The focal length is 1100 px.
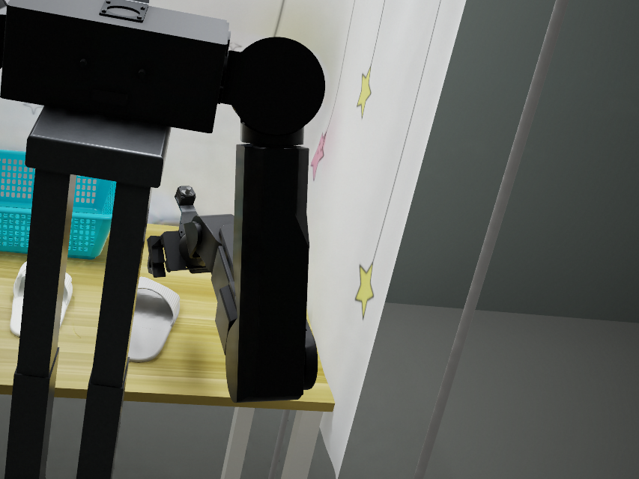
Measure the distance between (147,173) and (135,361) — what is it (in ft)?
1.948

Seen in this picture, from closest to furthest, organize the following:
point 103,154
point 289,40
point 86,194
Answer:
point 103,154, point 289,40, point 86,194

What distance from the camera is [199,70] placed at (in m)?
1.331

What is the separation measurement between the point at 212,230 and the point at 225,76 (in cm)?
35.3

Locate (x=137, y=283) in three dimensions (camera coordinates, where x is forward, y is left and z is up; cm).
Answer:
(138.8, 22.9, -5.5)

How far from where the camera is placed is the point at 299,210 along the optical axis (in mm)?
1400

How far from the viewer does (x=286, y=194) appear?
1386 mm

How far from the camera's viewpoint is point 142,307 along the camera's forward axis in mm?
1942

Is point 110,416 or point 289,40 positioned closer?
point 289,40

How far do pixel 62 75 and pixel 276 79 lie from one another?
0.846 feet

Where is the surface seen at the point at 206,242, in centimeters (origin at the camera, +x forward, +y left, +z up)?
(166.7, 17.1, -0.4)

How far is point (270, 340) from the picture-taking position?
4.617ft

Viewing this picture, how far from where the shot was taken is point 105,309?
4.514 ft

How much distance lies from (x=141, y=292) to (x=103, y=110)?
0.691 metres

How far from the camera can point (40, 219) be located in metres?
1.316

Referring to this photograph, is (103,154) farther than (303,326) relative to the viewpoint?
No

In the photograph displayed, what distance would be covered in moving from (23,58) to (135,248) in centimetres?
26.2

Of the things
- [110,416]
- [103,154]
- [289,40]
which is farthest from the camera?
[110,416]

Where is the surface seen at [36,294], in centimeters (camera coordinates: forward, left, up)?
(136.2, 35.0, -6.8)

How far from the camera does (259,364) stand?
1.408 metres

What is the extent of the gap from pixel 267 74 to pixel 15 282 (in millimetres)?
750

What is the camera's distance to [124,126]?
1334mm

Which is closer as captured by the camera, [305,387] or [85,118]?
[85,118]
